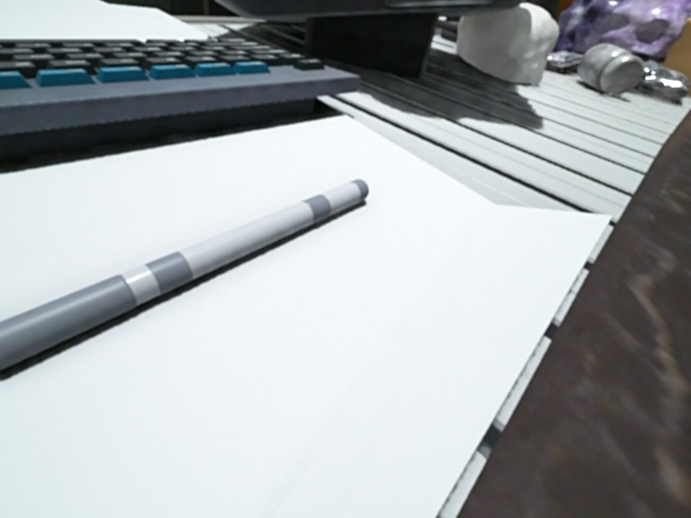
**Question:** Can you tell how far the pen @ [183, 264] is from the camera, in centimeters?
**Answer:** 8.7 centimeters

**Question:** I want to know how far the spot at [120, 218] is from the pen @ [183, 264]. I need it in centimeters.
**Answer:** 3.7 centimeters

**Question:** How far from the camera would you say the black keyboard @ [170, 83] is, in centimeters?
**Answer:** 14.7 centimeters

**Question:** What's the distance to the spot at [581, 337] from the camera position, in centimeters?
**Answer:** 10.2 centimeters

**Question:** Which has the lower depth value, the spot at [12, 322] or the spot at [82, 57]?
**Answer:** The spot at [12, 322]

